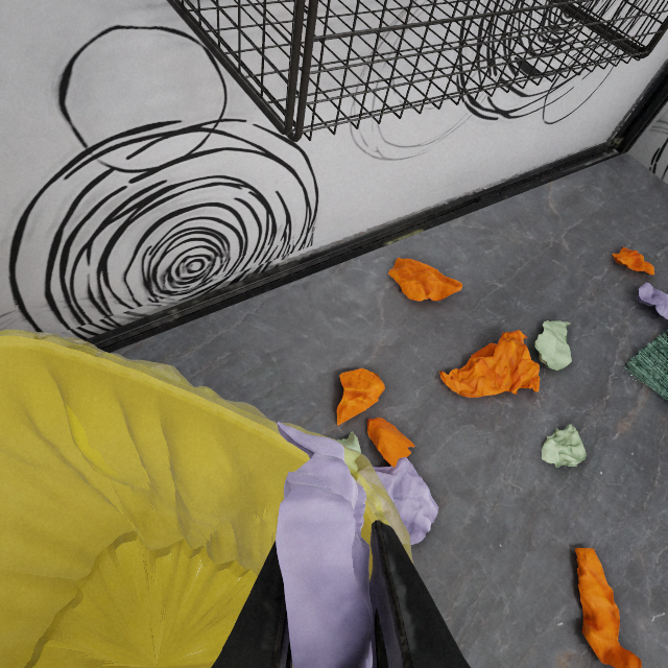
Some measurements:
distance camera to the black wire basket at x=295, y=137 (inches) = 7.5
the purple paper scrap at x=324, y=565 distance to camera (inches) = 2.9
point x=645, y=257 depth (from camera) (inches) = 25.7
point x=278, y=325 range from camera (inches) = 20.1
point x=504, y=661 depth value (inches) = 14.7
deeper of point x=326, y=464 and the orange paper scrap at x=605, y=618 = orange paper scrap at x=605, y=618
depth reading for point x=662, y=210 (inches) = 28.1
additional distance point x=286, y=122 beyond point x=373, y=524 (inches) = 3.5
